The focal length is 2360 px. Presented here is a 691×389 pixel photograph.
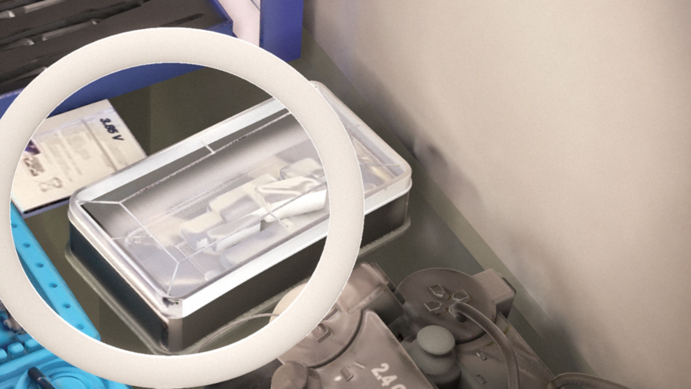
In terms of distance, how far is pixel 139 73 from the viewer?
1265mm

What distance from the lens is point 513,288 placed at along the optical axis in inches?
45.22

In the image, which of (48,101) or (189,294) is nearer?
(48,101)

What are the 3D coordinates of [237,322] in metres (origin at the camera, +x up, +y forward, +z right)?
(-0.059, 1.094, -0.050)

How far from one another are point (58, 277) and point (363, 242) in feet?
0.500

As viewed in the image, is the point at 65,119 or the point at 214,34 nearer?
the point at 214,34

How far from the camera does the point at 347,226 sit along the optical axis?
0.956m

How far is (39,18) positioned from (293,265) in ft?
0.749

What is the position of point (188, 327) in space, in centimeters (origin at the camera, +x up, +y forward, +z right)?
(-6.3, 112.1, -7.4)

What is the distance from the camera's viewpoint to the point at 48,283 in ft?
3.787

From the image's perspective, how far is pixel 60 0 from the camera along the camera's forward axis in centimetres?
129.4

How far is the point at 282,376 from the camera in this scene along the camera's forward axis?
1052 mm

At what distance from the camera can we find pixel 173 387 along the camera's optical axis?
3.210 feet

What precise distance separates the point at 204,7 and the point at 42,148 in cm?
12.9

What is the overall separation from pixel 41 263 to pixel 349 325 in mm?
183

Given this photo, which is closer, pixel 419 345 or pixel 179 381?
pixel 179 381

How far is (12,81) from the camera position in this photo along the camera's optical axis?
1.247 metres
